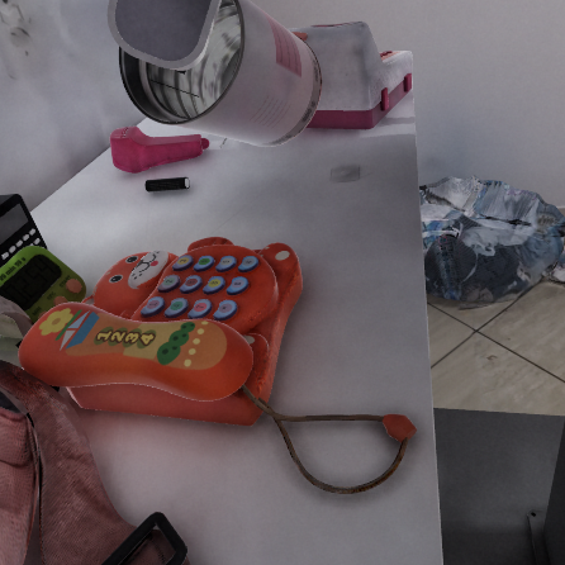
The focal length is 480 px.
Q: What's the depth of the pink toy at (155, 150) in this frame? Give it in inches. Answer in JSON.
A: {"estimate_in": 23.2}
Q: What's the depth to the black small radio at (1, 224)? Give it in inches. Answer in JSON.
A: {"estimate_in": 16.2}
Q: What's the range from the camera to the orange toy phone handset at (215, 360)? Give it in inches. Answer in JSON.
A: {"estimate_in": 9.4}
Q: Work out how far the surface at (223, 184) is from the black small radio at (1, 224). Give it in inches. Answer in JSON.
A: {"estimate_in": 8.7}
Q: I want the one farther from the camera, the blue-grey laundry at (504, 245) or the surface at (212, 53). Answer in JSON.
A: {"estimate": "blue-grey laundry at (504, 245)"}
